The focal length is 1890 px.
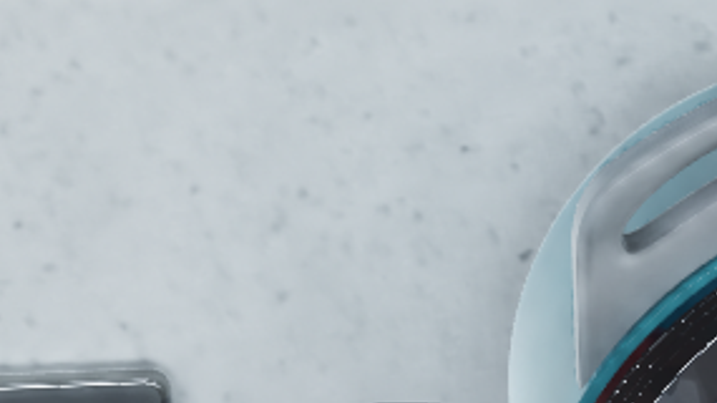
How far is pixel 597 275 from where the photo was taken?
236 millimetres

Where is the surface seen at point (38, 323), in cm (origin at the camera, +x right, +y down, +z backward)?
(-5.4, 2.1, -32.7)

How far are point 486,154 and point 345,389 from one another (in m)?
0.049

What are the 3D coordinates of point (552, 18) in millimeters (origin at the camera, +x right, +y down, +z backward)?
(32, -30, -308)

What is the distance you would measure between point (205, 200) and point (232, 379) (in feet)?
0.109

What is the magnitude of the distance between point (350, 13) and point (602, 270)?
88 mm

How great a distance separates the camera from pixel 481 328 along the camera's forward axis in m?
0.327

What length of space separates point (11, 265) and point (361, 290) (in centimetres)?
5.9

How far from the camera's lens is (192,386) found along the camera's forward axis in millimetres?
331

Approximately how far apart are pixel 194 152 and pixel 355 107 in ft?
0.091

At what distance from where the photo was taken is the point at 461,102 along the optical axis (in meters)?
0.313

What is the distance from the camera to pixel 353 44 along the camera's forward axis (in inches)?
12.20

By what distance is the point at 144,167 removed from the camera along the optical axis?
1.042ft

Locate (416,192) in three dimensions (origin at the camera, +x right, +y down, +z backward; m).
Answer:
(0.010, -0.001, -0.318)

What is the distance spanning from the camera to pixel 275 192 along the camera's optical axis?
31.9cm

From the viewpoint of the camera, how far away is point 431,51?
31.0cm

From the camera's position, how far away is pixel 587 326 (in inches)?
9.43

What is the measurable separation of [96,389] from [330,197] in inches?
2.05
